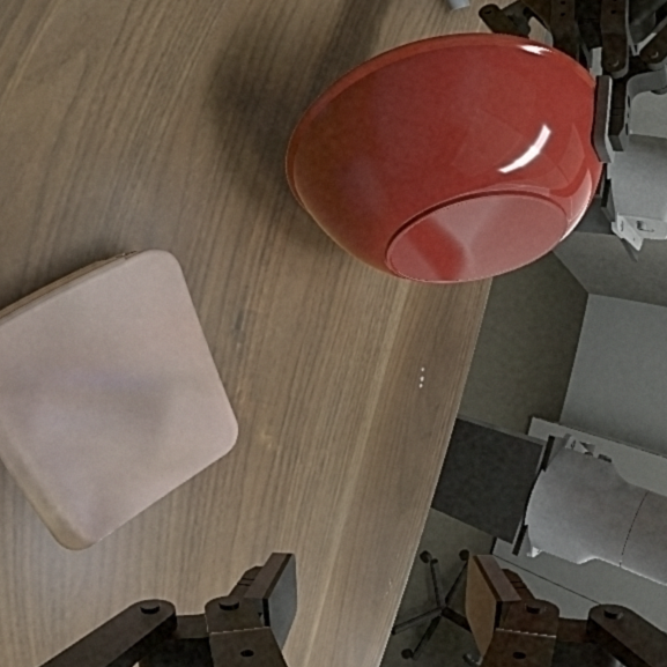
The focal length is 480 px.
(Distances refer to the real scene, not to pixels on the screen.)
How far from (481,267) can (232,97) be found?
0.16 metres

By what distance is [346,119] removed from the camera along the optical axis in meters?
0.18

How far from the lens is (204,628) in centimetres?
9.4

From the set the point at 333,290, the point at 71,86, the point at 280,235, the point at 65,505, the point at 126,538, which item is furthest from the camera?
the point at 333,290

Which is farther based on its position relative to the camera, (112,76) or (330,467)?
(330,467)

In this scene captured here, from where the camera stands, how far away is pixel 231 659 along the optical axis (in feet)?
0.22

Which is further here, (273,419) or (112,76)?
(273,419)

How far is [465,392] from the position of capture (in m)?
1.98

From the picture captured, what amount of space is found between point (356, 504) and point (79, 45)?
13.63 inches

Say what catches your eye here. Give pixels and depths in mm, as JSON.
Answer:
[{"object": "pale pink box", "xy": [104, 444], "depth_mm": 172}, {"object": "red bowl", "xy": [472, 172], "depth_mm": 170}]

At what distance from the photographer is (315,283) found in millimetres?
297

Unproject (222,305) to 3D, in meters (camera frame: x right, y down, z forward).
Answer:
(-0.060, -0.016, 0.258)

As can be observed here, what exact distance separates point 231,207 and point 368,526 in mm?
259

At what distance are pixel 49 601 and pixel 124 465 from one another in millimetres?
112

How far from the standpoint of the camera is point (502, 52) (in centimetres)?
15.6

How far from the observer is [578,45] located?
184 millimetres

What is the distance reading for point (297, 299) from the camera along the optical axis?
0.952 feet

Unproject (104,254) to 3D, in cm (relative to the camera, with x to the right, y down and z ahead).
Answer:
(-10.8, -4.1, 21.3)
